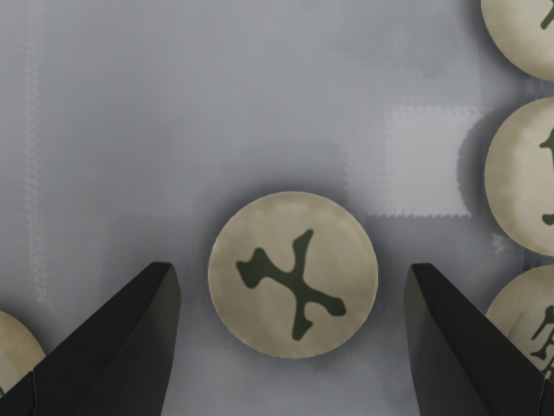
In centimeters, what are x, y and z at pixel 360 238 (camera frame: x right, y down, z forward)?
(1.6, 0.6, 8.4)

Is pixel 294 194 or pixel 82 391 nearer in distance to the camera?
pixel 82 391

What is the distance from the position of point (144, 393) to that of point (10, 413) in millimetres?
25

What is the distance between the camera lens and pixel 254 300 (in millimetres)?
87

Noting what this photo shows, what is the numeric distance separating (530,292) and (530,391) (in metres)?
0.045

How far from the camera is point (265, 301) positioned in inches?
3.42

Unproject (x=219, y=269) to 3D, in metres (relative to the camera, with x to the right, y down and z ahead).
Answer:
(-0.012, 0.012, 0.087)

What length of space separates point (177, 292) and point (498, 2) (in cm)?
9.0

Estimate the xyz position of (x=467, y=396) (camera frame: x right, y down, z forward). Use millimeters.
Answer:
(25, 26, 50)

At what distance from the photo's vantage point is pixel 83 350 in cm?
5.7

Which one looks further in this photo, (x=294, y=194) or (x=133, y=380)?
(x=294, y=194)

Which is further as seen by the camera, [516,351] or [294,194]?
[294,194]

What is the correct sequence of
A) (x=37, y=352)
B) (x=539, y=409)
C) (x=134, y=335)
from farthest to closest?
1. (x=37, y=352)
2. (x=134, y=335)
3. (x=539, y=409)

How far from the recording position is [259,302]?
0.286 ft

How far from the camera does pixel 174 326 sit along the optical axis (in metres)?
0.080

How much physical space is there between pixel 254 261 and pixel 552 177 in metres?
0.065

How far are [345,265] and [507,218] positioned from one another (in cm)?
3.6

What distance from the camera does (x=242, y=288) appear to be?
0.087 m

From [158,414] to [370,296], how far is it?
4.8cm

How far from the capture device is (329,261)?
0.085 metres

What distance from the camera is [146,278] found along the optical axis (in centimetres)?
7.5

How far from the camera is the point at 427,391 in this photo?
0.065 meters

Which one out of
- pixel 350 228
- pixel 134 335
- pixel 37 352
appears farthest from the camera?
pixel 37 352
